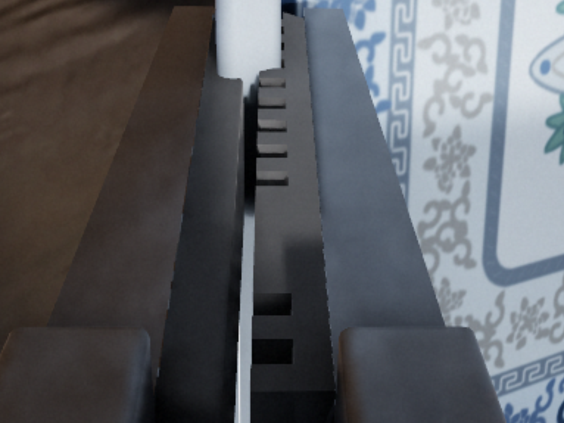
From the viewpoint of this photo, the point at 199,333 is 0.05 metres away.
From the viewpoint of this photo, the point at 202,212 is 0.06 metres away.
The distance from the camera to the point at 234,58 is 0.08 metres.
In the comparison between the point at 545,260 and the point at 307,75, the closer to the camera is the point at 307,75.
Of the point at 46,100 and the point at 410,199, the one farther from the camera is the point at 46,100.
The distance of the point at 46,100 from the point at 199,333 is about 0.17 metres.
